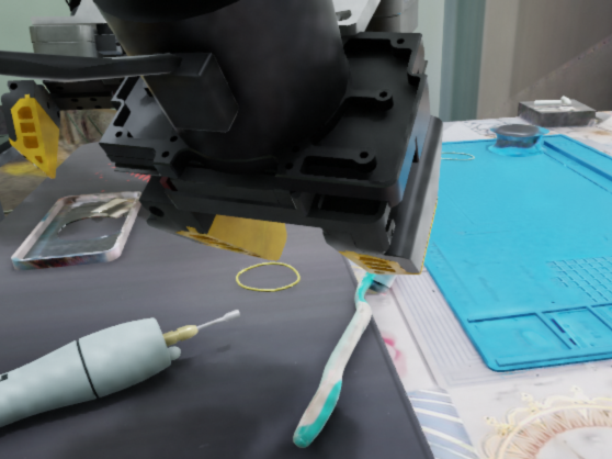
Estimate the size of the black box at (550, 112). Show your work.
Physical size ≈ 11.4 cm
Edge pixels: (517, 114), (595, 110)
Size in the image = √((595 - 517)² + (114 - 110)²) = 78 px
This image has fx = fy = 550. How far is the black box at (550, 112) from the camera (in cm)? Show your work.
Depth = focal length × physical size / size in the image = 550 × 11.4 / 78 = 80.4 cm
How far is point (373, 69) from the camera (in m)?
0.171
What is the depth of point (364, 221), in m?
0.158
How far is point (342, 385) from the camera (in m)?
0.294
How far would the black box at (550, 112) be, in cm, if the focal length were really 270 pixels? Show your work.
Depth = focal length × physical size / size in the image = 270 × 11.4 / 78 = 39.5 cm
